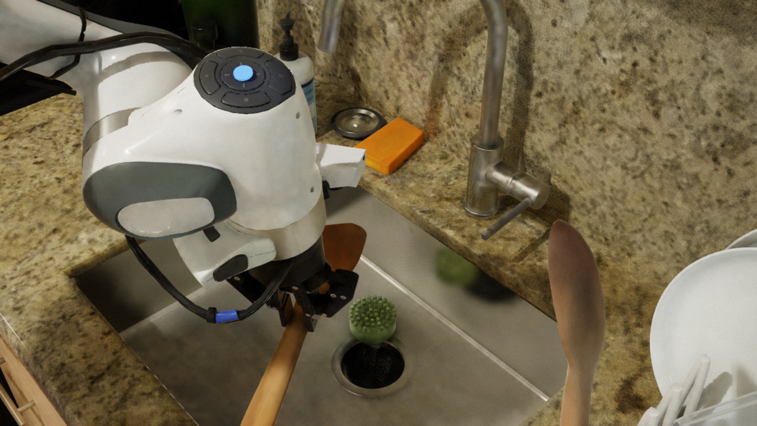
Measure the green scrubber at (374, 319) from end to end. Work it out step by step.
Actual span ≈ 6.2 cm
Edges: (349, 319), (395, 319)
Apparent span = 395 - 349 = 46 px
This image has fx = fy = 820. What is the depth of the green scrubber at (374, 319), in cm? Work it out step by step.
Depth = focal length * actual span / apparent span = 820 * 6.2 / 46 = 110.5 cm
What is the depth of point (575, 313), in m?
0.49
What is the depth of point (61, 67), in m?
0.64
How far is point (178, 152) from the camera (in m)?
0.58
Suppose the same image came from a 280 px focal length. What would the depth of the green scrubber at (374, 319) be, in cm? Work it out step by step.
Depth = focal length * actual span / apparent span = 280 * 6.2 / 46 = 37.7 cm
